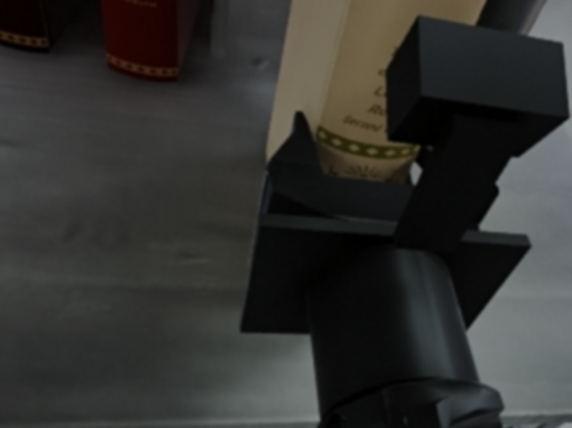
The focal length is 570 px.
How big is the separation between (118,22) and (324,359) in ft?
1.10

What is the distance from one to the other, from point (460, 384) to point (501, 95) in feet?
0.26

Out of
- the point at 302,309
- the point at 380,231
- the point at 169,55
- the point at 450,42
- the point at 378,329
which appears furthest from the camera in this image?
the point at 169,55

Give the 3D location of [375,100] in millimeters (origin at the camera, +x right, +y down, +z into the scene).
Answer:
(35, -42, 224)

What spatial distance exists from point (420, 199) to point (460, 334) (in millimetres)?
52

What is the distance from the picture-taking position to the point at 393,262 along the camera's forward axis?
0.19 meters

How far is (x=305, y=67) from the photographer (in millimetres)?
288

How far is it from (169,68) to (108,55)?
1.77 inches

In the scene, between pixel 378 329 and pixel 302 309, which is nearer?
pixel 378 329

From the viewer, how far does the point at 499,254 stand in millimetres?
208

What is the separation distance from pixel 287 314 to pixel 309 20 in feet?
0.48

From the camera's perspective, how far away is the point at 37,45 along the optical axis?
465 millimetres

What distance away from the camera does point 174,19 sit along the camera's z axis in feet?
1.44

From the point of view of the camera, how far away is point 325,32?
245mm

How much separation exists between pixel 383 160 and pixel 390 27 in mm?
58

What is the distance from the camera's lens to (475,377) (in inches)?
6.81

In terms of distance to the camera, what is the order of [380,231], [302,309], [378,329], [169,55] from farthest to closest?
[169,55], [302,309], [380,231], [378,329]

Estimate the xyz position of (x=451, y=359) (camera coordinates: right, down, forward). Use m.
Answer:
(0.053, 0.046, 0.170)

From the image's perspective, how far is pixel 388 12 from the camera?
201 millimetres

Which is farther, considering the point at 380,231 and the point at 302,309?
the point at 302,309

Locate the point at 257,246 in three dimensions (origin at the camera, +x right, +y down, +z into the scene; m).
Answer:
(-0.009, 0.012, 0.197)

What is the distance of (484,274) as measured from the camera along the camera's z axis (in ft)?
0.71

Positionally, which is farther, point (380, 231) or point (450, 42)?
point (380, 231)
